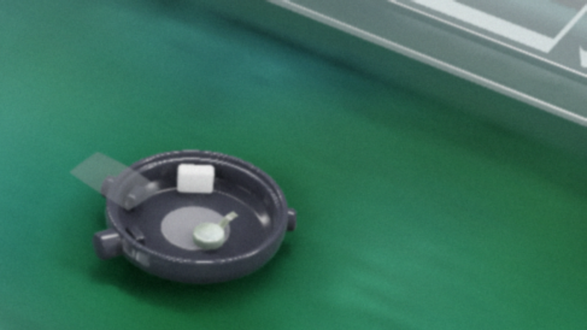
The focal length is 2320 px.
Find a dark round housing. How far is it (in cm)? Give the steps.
Location: (189, 192)
Edge pixels: (106, 219), (296, 214)
Span in pixels = sqrt((296 - 106)^2 + (219 - 214)^2) = 190 px
True span ≈ 4.8 cm
Depth = focal length * true span / span in pixels = 2320 * 4.8 / 190 = 58.6 cm
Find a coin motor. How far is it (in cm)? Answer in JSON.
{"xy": [211, 236], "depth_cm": 57.4}
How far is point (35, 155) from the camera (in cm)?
60.5
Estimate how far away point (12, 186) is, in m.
0.595
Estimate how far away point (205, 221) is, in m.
0.582
